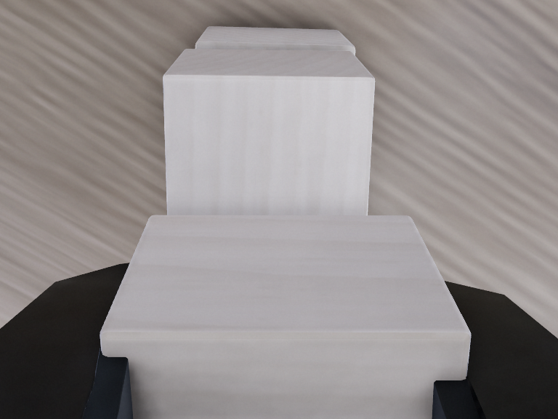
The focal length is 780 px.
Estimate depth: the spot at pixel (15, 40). 16.5 cm
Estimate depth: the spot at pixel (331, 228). 8.7 cm
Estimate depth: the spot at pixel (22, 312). 7.4 cm
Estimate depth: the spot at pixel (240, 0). 16.3 cm
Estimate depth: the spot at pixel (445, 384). 6.5 cm
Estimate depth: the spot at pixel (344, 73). 11.1 cm
